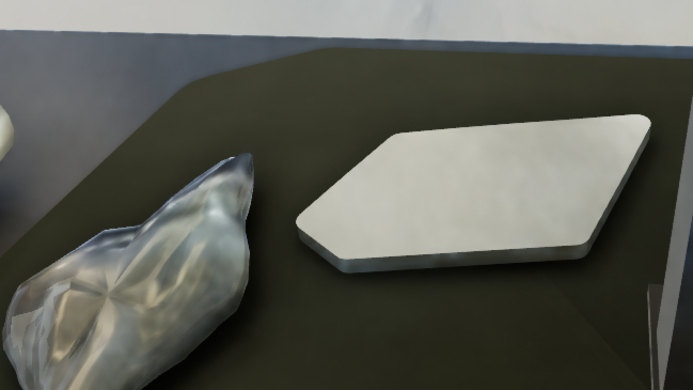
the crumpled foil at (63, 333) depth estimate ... 14 centimetres
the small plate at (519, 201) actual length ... 7 centimetres
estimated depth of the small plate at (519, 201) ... 18 centimetres
